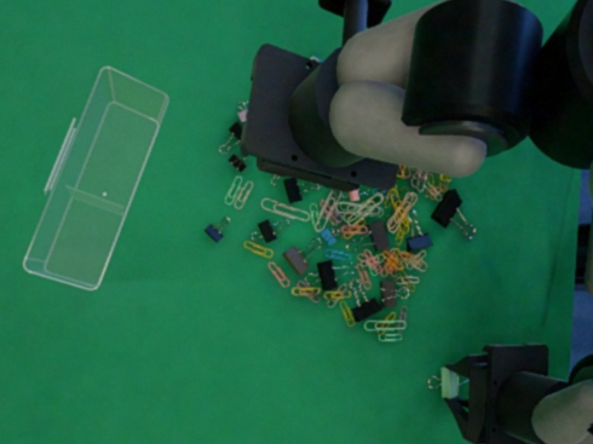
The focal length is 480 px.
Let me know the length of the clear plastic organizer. 16.2 centimetres.
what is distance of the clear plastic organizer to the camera 38.2 centimetres.
